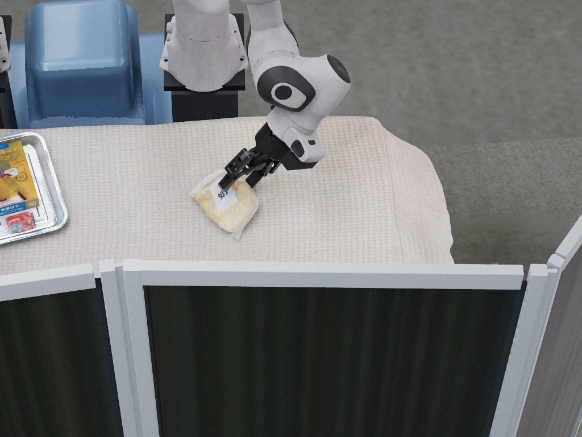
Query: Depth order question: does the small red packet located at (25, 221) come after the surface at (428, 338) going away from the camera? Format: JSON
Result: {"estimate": true}
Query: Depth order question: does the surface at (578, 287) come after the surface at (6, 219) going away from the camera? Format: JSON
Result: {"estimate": false}
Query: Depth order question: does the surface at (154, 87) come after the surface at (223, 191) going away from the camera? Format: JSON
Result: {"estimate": true}
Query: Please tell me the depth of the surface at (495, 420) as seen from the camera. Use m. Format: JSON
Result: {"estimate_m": 2.24}
